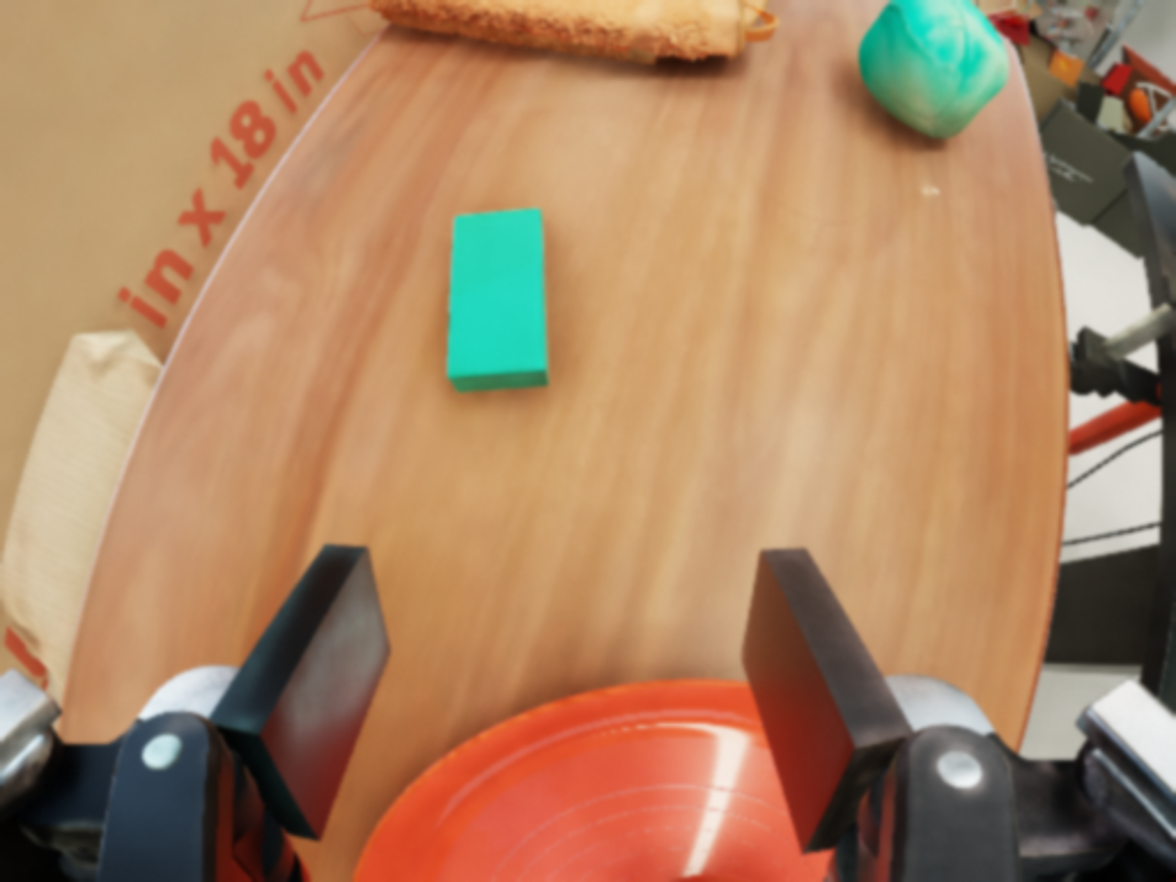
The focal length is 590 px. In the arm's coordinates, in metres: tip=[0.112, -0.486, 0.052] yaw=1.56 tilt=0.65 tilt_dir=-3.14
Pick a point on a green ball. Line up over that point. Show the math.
Green ball: pixel (947, 65)
Going straight down, the gripper lands at: (579, 592)
Error right in the image ≈ 0.142 m
Error up in the image ≈ 0.182 m
Image right, in the arm's axes = (cos(yaw), sin(yaw)) = (cos(1.56), sin(1.56)) = (0.011, 1.000)
Image up, in the arm's axes = (-sin(yaw), cos(yaw)) = (-1.000, 0.011)
Move = error right * image right + error up * image up = 0.142 * (0.011, 1.000) + 0.182 * (-1.000, 0.011) = (-0.180, 0.144) m
Target = tip + move = (0.112, -0.486) + (-0.180, 0.144) = (-0.068, -0.342) m
Length of the move = sqrt((-0.180)^2 + 0.144^2) = 0.231 m
Lined up already (within 0.02 m)? 0.231 >= 0.02, so no
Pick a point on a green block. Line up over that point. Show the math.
Green block: pixel (504, 320)
Going straight down, the gripper lands at: (579, 592)
Error right in the image ≈ -0.022 m
Error up in the image ≈ 0.079 m
Image right, in the arm's axes = (cos(yaw), sin(yaw)) = (cos(1.56), sin(1.56)) = (0.011, 1.000)
Image up, in the arm's axes = (-sin(yaw), cos(yaw)) = (-1.000, 0.011)
Move = error right * image right + error up * image up = -0.022 * (0.011, 1.000) + 0.079 * (-1.000, 0.011) = (-0.079, -0.021) m
Target = tip + move = (0.112, -0.486) + (-0.079, -0.021) = (0.033, -0.507) m
Length of the move = sqrt((-0.079)^2 + (-0.021)^2) = 0.082 m
Lined up already (within 0.02 m)? 0.082 >= 0.02, so no
